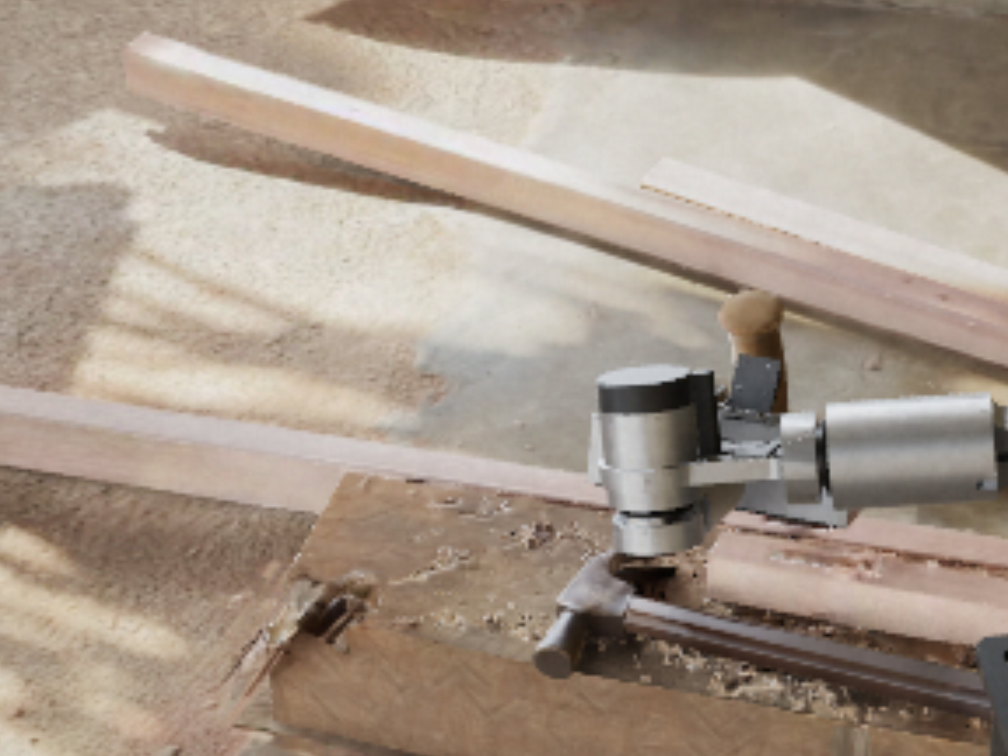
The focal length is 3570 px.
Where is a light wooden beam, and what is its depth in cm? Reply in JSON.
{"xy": [848, 575], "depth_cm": 220.7}
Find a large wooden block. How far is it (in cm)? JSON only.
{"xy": [467, 617], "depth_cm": 223.9}
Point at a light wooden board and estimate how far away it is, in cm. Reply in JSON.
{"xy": [922, 316], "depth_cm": 260.6}
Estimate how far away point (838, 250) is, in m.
2.66
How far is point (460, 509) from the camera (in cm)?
233.5
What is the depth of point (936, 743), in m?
2.14
